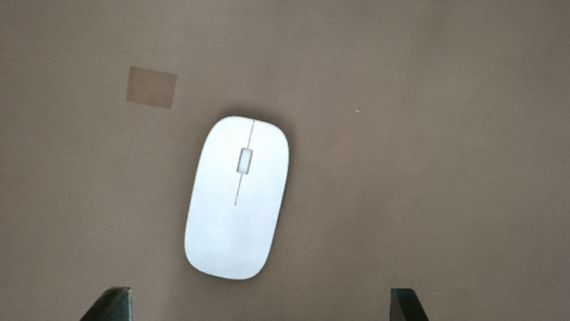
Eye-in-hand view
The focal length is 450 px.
### the white mouse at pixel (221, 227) less than 61 mm from the end effector fingertips
(yes/no)
No.

### How far is it, along the gripper's heading, from the fingertips to the spot at pixel (504, 258) in mm? Reply in plain English.
156 mm forward.

### Tell me how the hand must move, in its own frame, to be at the spot at pixel (304, 93). Measure in mm. Reply in plain English.
18 mm right, 66 mm up and 152 mm forward from the fingertips.

### in gripper-cam coordinates, is the spot at pixel (281, 128) an up move or a down move? Reply in plain English.
Shift up, then it points at the spot at pixel (281, 128).

### Tell me if the spot at pixel (504, 258) is further right than the fingers. (yes/no)
Yes.

### Q: lateral offset of the spot at pixel (281, 128) from the end effector's fingertips. Measure in mm. Reply in plain English.
2 mm right, roughly.

### would 330 mm of forward travel leave the gripper short of the spot at pixel (281, 128)
(yes/no)
No.

